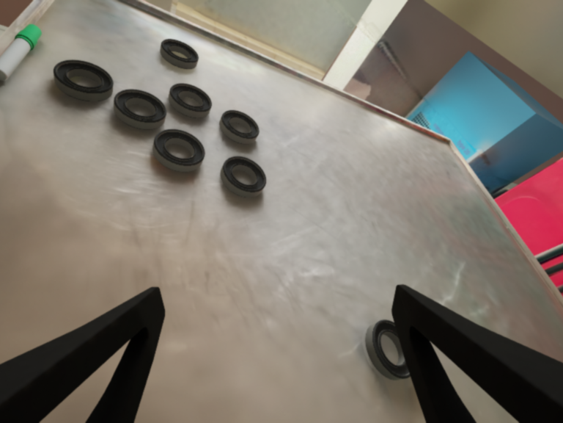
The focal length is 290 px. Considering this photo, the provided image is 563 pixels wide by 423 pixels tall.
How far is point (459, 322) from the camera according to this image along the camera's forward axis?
0.078 meters

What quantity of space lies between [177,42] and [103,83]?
231 millimetres

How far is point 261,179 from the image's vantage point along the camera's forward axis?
1.557 ft

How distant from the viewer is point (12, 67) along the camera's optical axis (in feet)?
1.191

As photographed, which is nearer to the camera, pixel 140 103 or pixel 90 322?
pixel 90 322

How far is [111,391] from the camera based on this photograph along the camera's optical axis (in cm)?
8.8

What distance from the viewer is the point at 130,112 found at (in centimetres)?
41.7

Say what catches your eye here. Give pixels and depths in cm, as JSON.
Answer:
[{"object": "white marker pen", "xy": [17, 53], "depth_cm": 37.5}, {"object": "dark grey ring", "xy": [97, 74], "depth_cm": 42.9}]

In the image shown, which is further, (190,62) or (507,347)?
(190,62)

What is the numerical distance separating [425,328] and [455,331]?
0.015m

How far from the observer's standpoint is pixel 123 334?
0.277 feet

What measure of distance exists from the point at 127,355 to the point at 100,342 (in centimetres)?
2.5

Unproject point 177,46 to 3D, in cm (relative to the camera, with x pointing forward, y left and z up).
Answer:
(58.5, 21.7, 34.0)

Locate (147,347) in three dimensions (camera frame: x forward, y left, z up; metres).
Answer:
(0.099, 0.047, -0.047)

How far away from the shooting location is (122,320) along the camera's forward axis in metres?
0.084

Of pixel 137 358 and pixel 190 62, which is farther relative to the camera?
pixel 190 62

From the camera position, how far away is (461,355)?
0.073m

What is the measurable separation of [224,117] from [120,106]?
17.2cm
